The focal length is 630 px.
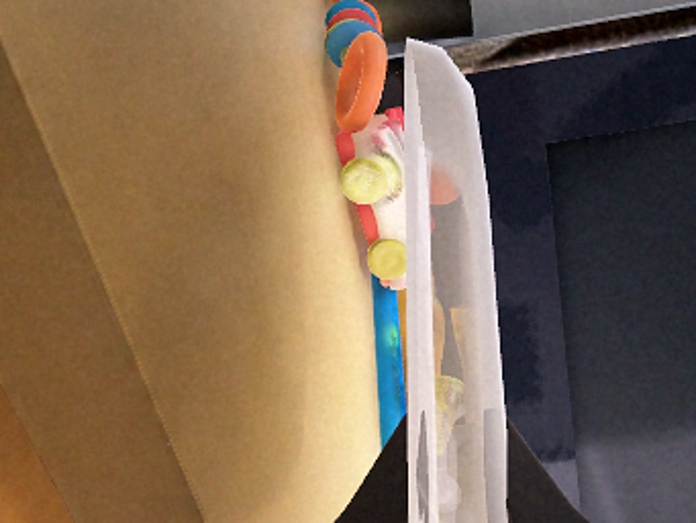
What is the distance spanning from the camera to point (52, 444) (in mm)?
120

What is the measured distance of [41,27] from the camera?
0.098 m

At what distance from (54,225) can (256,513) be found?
0.084 m

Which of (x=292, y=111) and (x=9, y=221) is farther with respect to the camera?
(x=292, y=111)

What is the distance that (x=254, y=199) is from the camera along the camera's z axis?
18.3 centimetres

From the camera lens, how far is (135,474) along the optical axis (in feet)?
0.400

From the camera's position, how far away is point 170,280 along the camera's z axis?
0.413 ft

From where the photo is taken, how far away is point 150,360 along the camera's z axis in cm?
11.4

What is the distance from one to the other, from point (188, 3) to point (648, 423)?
1.590ft

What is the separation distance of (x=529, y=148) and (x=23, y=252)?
1.176ft

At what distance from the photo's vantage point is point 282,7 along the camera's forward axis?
0.841 feet

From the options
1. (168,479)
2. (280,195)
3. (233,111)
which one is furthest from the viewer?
(280,195)

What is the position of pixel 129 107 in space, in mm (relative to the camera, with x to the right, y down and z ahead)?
(-39, -28, 120)

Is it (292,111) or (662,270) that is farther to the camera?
(662,270)

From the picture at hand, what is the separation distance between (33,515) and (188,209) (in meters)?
0.081

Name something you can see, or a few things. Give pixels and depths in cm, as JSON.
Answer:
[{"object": "orange ring rattle", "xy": [360, 99], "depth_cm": 30.6}, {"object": "translucent plastic lid", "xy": [460, 235], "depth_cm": 8.3}]

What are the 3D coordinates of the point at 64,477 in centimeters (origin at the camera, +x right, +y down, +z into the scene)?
(-5.1, 3.9, 12.4)

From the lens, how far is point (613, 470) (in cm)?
51.9
